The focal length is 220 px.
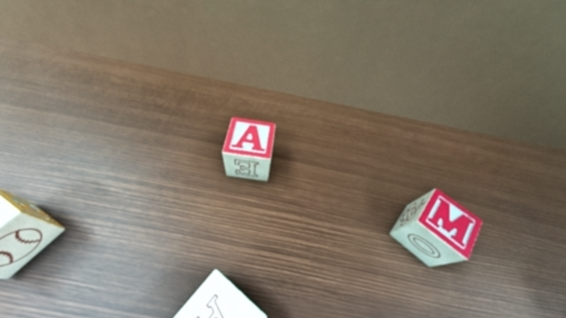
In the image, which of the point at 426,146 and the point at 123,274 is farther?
the point at 426,146

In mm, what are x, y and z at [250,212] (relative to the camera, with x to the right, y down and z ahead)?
(-22, 36, 144)

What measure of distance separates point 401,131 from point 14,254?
0.27 meters

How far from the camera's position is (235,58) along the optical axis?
19.0 centimetres

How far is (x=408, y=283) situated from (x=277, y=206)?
0.09 m

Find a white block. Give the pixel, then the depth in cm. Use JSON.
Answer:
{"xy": [16, 235], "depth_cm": 10.0}

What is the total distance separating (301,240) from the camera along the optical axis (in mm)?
138

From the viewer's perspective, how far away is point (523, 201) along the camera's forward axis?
179 millimetres

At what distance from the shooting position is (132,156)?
0.15 metres

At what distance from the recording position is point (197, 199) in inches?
5.68

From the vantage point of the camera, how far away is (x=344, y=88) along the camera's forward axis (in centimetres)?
19.9

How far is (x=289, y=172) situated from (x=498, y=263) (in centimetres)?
15.3

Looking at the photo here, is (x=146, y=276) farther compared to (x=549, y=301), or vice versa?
(x=549, y=301)

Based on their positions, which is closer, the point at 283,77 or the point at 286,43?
the point at 286,43

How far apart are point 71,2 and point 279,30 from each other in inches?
6.52

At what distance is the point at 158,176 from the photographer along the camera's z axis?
0.490 ft

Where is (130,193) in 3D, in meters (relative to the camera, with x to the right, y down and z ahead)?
(-0.100, 0.023, 0.140)

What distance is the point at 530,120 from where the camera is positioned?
19.9cm
